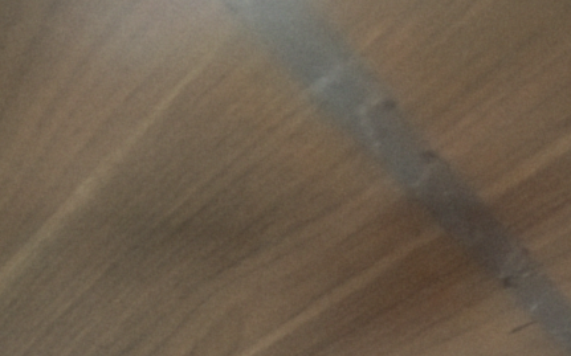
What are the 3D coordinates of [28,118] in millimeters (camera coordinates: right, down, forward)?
(-84, -20, 151)

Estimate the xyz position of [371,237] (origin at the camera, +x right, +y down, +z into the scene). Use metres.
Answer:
(0.036, 0.024, 0.176)

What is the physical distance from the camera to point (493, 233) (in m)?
0.174

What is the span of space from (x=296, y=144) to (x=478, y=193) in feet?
0.243

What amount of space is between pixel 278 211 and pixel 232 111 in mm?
44

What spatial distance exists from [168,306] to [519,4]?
18.1cm

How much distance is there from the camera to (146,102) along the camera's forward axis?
0.147 m

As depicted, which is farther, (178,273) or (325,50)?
(178,273)

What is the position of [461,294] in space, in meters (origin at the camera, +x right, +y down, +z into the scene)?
(0.081, 0.053, 0.194)

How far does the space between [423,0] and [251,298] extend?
0.140 metres

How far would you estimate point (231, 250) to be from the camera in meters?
0.182

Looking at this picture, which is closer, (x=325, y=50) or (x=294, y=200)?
(x=325, y=50)

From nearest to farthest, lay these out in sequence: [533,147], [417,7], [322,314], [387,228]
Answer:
[417,7] < [533,147] < [387,228] < [322,314]

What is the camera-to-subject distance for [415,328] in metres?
0.207

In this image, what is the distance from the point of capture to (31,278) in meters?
0.192

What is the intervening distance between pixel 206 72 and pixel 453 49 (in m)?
0.079

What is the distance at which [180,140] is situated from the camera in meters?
0.154

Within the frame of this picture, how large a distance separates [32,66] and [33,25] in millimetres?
13

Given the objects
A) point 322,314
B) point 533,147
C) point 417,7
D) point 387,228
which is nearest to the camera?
point 417,7

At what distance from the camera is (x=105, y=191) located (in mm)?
167

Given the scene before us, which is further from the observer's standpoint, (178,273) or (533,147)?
(178,273)

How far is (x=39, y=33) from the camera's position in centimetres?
13.6

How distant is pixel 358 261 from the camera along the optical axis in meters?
0.184
